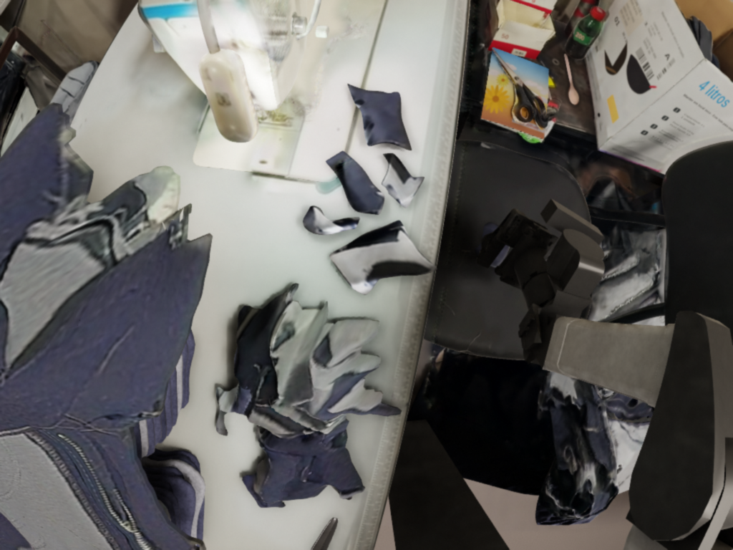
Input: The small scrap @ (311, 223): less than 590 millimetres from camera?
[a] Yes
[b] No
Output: [a]
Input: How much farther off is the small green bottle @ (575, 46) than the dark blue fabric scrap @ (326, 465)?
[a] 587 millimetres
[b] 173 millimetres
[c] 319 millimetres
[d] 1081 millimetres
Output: [c]
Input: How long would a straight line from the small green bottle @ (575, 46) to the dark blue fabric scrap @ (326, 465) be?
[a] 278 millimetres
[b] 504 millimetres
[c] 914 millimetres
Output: [c]
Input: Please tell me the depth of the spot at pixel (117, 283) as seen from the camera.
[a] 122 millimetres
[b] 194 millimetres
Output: [b]
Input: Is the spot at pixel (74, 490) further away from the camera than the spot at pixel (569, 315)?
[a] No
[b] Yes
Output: [a]
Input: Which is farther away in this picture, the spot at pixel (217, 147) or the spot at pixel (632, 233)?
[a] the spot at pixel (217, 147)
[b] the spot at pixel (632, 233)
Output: [b]
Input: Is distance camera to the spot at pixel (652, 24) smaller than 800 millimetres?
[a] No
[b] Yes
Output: [b]
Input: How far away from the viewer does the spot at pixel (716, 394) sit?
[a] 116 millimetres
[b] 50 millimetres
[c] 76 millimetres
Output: [a]
